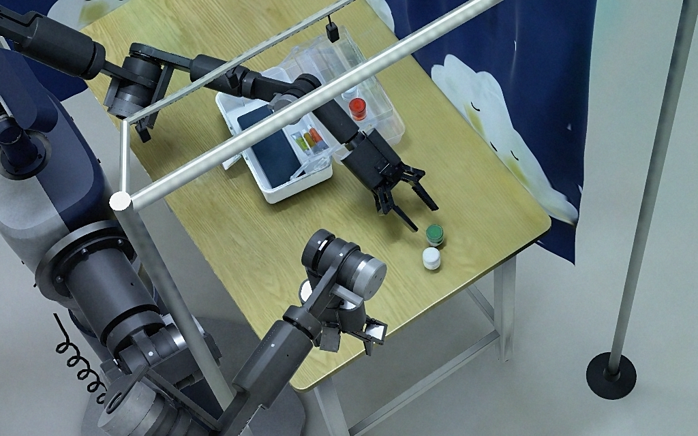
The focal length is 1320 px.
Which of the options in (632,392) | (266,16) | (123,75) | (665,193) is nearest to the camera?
(123,75)

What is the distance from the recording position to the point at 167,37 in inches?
112.94

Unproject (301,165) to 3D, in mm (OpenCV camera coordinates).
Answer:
(-95, -106, 2648)

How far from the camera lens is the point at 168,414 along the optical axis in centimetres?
159.2

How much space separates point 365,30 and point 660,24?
1.167 metres

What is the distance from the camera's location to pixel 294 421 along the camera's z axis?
3.176m

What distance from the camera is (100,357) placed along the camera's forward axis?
8.648ft

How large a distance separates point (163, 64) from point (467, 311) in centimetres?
113.4

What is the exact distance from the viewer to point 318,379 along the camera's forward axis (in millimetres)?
2467

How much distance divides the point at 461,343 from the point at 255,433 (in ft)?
1.815

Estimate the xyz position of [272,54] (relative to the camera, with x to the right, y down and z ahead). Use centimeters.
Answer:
(-16.4, -35.1, 282.1)

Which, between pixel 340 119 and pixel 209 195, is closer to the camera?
pixel 340 119

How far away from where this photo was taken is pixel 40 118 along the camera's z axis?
1.895 m

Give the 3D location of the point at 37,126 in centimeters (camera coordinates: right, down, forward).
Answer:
(-45.0, -13.2, 190.1)

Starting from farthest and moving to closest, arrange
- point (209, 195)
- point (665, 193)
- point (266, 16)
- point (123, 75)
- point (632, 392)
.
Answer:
point (665, 193), point (632, 392), point (266, 16), point (209, 195), point (123, 75)

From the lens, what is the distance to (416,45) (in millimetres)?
1537

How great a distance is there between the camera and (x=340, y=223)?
2.615m

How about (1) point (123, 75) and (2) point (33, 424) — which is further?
(2) point (33, 424)

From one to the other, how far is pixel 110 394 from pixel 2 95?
47.7 centimetres

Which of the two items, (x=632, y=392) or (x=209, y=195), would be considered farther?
(x=632, y=392)

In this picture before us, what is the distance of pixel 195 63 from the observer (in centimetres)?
248.3

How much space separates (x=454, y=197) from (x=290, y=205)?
328mm

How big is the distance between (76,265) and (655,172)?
993 mm
